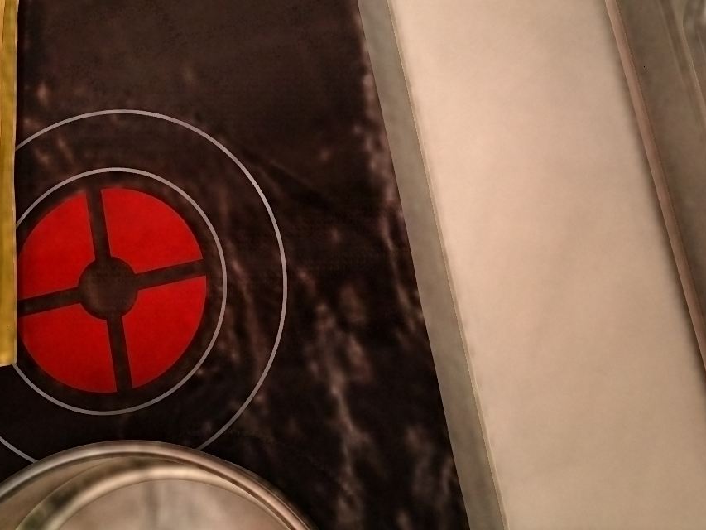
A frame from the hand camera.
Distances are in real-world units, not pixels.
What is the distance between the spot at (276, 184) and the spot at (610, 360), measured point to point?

8.8 cm

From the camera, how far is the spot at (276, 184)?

21.4 cm

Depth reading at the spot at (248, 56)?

21.9 cm

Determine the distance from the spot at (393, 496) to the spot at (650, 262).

7.9 cm

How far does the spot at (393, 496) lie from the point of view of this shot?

20.0 cm

